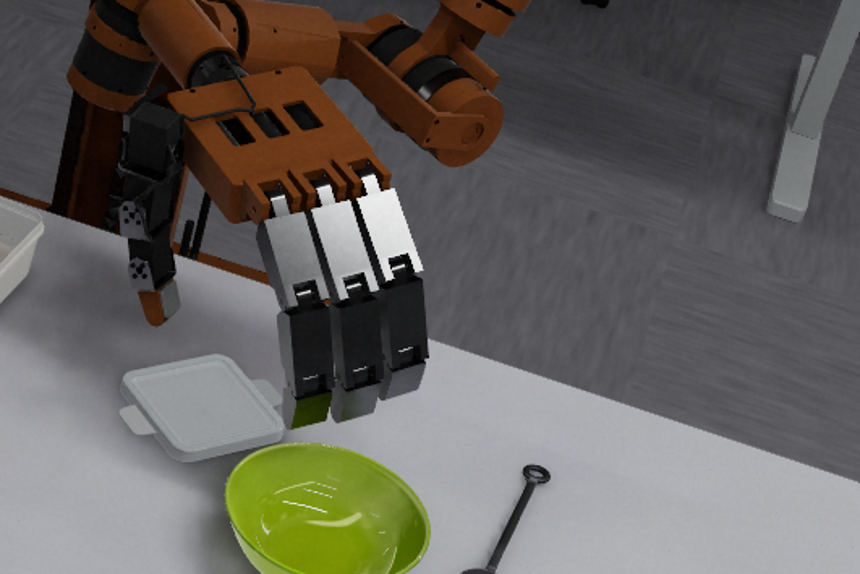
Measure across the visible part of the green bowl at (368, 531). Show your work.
Real size ≈ 15.0 cm
Opposite edges: (225, 508), (424, 508)
Size in the image = 424 - 225 = 199 px
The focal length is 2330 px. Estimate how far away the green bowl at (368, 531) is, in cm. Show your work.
Distance = focal length * real size / size in the image = 2330 * 15.0 / 199 = 175.6 cm
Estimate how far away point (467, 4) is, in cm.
201.2
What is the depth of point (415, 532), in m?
1.678
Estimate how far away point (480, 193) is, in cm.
366.0
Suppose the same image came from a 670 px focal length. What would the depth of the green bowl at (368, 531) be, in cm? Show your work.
Distance = focal length * real size / size in the image = 670 * 15.0 / 199 = 50.5 cm
